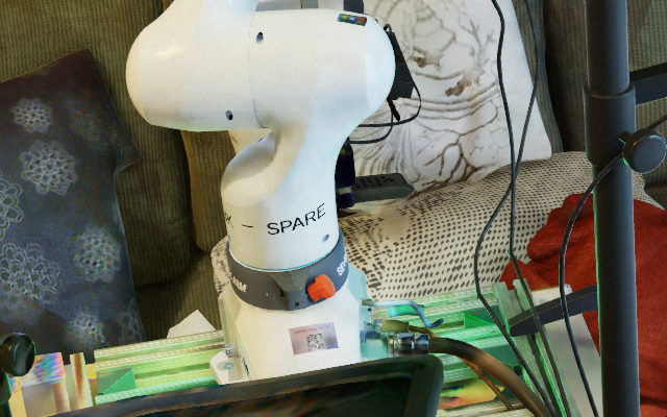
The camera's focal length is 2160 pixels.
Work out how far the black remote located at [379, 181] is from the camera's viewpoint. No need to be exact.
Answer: The depth of the black remote located at [379, 181] is 2.7m.
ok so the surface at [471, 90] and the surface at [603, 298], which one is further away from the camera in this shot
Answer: As for the surface at [471, 90] and the surface at [603, 298], the farther away is the surface at [471, 90].
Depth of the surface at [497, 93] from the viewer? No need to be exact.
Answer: The surface at [497, 93] has a depth from the camera of 2.9m.
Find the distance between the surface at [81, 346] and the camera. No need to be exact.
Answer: The camera sees the surface at [81, 346] at a depth of 2.8m.
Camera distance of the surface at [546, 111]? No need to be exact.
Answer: The camera sees the surface at [546, 111] at a depth of 3.0m.
